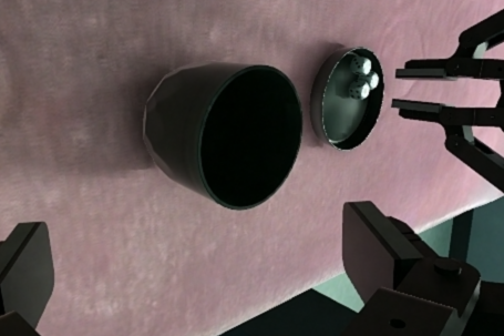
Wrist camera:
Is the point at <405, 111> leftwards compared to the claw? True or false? False.
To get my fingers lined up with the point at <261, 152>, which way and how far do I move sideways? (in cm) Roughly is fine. 4 centimeters right, approximately.
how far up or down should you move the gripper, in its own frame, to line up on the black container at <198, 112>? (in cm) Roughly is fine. Go 2 centimeters up.
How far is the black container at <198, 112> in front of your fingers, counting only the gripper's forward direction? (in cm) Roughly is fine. About 9 centimeters.
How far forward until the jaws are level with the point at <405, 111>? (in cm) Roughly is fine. Roughly 22 centimeters ahead of the tips.
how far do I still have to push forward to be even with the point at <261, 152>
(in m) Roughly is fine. Looks like 0.15 meters.
